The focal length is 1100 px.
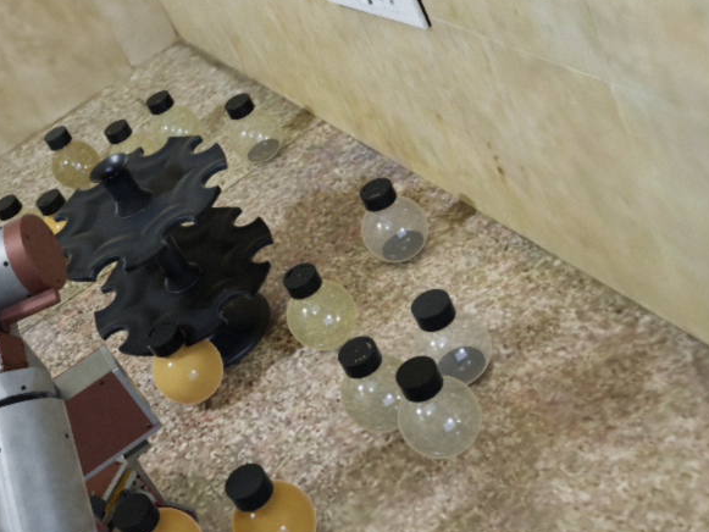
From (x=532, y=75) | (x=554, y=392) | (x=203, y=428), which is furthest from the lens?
(x=203, y=428)

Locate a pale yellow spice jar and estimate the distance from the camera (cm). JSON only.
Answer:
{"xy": [323, 317], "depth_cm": 122.6}

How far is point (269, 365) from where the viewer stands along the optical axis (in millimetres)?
1294

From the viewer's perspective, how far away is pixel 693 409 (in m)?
1.010

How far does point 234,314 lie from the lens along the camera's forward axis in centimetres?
135.8

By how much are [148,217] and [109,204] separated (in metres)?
0.085

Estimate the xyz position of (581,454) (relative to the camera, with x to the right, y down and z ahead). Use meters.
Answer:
(0.210, 0.175, 1.021)

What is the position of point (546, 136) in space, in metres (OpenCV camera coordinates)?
(0.186, -0.126, 1.070)

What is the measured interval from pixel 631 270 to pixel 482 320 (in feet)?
0.599

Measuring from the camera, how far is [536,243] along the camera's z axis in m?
1.266

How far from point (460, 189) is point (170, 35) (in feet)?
3.235

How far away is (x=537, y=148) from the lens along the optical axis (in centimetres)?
110.4

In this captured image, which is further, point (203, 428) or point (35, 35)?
point (35, 35)

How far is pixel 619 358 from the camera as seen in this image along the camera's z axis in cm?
109.1

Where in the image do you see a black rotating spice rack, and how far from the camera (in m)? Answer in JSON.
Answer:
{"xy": [129, 212], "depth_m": 1.238}

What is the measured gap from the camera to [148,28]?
211.3 centimetres

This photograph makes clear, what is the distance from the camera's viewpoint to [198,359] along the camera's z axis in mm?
1234

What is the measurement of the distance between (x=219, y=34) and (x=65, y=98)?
1.249ft

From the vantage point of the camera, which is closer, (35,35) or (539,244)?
(539,244)
